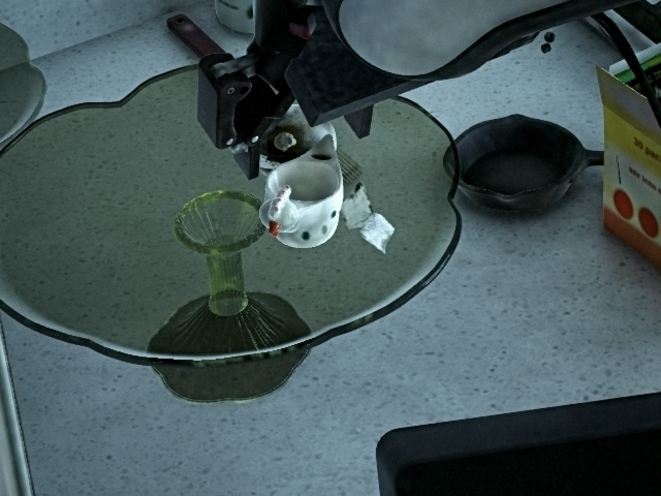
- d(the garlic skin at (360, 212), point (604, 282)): 0.21 metres
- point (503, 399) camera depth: 1.60 metres
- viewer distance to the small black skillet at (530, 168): 1.78 metres
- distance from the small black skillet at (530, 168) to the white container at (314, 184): 0.27 metres
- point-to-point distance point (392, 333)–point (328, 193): 0.14 metres
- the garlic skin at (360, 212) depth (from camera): 1.57 metres
